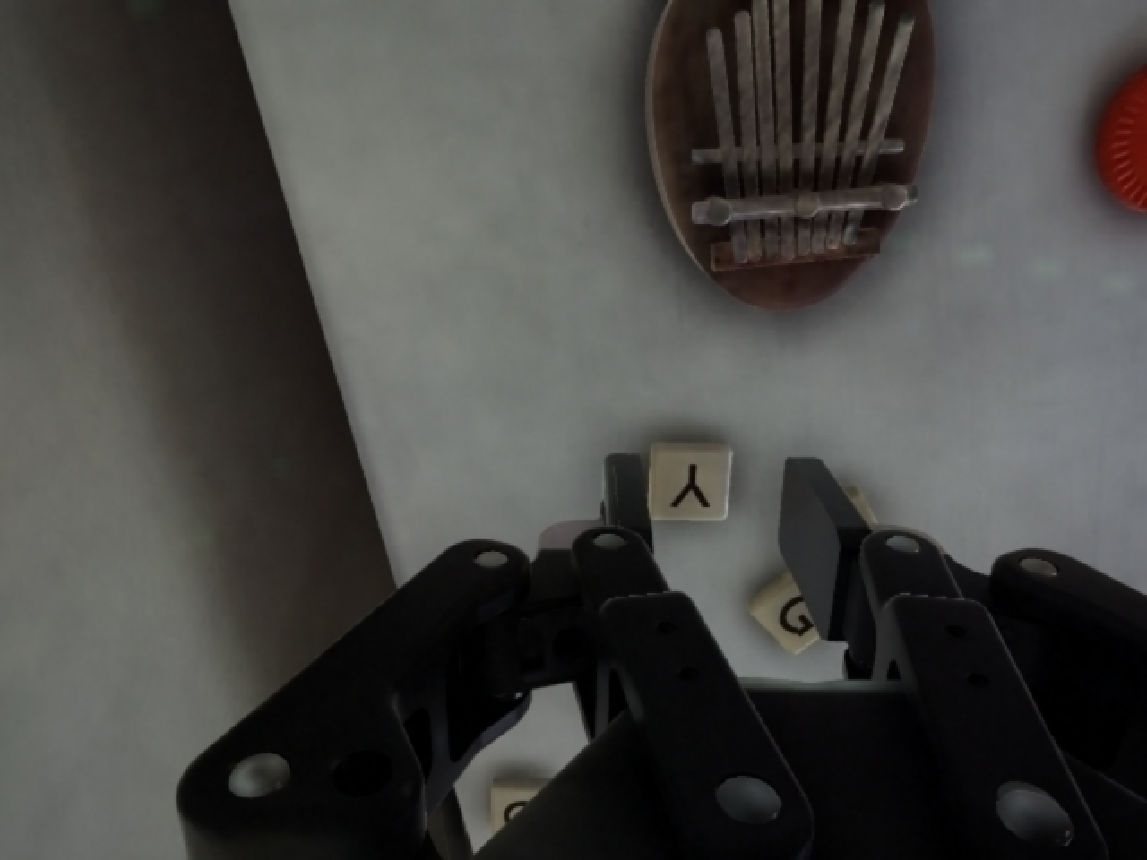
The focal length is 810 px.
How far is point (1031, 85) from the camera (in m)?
0.170
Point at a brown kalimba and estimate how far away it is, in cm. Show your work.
Pixel: (807, 205)
Endpoints: (651, 154), (922, 154)
Apparent size = 922 - 651 = 271 px
Physical size ≈ 5.2 cm
Depth = focal length * physical size / apparent size = 810 * 5.2 / 271 = 15.5 cm
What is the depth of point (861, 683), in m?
0.101
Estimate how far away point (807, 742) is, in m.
0.089
